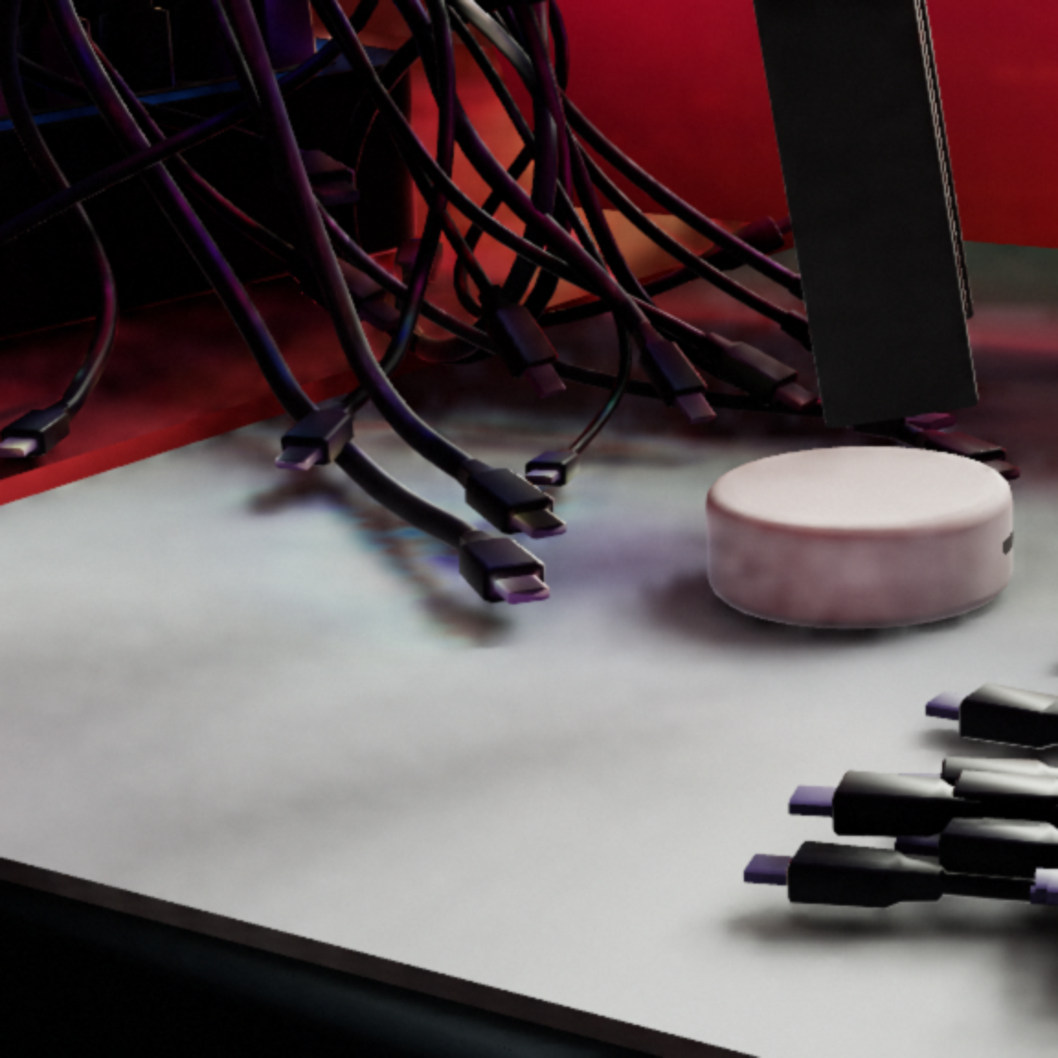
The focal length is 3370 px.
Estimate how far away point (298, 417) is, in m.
0.633
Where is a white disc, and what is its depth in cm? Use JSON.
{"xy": [783, 557], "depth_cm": 52.4}
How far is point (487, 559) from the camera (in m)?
0.536
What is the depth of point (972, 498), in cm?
53.2
